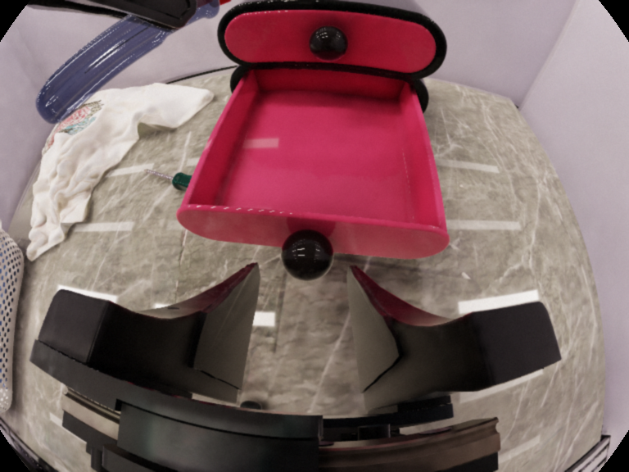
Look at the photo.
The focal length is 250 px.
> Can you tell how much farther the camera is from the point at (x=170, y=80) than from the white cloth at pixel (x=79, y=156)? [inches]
about 6.8 inches
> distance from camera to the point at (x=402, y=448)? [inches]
about 1.0 inches
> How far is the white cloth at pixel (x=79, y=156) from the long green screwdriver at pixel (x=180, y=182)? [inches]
about 8.2 inches
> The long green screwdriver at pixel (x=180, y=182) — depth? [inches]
about 10.4 inches
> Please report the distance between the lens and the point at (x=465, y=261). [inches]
about 9.6 inches
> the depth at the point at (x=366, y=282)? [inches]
about 4.5 inches
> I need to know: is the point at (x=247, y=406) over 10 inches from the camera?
no
